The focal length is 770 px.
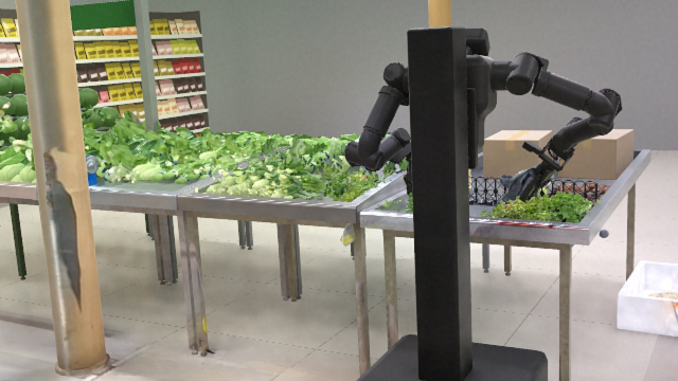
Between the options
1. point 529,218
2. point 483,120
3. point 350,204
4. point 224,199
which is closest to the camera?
point 483,120

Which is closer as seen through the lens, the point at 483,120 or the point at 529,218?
the point at 483,120

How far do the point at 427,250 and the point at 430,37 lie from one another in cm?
68.6

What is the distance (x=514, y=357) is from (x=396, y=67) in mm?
1126

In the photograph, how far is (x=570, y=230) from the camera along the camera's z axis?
8.741 feet

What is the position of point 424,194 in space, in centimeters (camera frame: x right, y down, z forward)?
(27.6, 1.2, 249.8)

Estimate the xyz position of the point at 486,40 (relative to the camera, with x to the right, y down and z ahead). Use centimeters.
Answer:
(51.2, -52.0, 267.1)

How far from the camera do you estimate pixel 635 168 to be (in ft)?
12.00

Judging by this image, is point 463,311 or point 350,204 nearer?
point 463,311

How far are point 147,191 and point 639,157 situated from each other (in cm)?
247.4

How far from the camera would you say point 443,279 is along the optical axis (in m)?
2.52

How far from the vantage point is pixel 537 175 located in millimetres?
2942

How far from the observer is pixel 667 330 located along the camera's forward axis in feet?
11.78

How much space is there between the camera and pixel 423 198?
8.208 feet

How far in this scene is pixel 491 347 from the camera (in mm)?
2879

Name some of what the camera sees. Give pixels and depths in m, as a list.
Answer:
- black plastic lattice divider [471,201]: 3.348 m
- bok choy [290,180]: 3.398 m
- cilantro trimmings [523,215]: 2.826 m

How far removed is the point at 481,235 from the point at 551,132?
1510 millimetres

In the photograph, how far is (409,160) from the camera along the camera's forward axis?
117.55 inches
